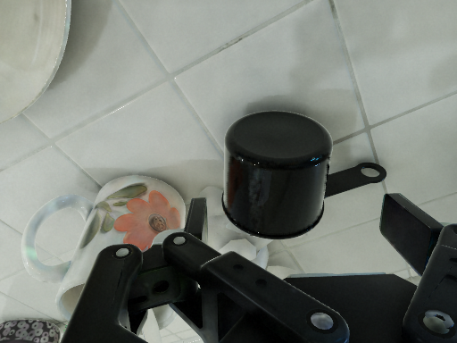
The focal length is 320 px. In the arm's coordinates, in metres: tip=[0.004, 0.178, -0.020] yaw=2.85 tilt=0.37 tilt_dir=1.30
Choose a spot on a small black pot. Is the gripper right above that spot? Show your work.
Small black pot: at (284, 194)
Where the gripper would land: (282, 175)
Error right in the picture ≈ 0.003 m
Error up in the picture ≈ -0.015 m
Picture right, in the arm's axes = (cos(yaw), sin(yaw)) = (cos(2.85), sin(2.85)) = (-0.958, 0.287)
Picture up, in the arm's axes = (-sin(yaw), cos(yaw)) = (-0.287, -0.958)
Move = error right * picture right + error up * picture up = 0.003 * (-0.958, 0.287) + (-0.015) * (-0.287, -0.958) = (0.001, 0.015) m
New position = tip + move = (0.004, 0.178) + (0.001, 0.015) = (0.005, 0.193) m
Length of the move = sqrt(0.001^2 + 0.015^2) = 0.015 m
Lined up (within 0.02 m)? 0.015 < 0.02, so yes
